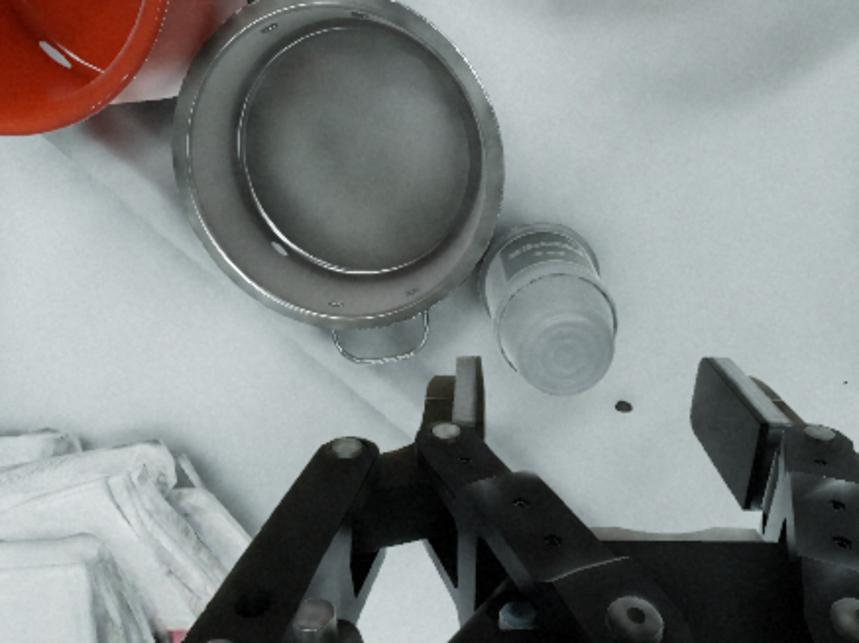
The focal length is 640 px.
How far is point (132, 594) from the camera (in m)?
0.248
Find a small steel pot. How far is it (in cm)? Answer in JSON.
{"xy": [384, 197], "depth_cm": 23.0}
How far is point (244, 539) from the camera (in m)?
0.275
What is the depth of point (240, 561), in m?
0.091
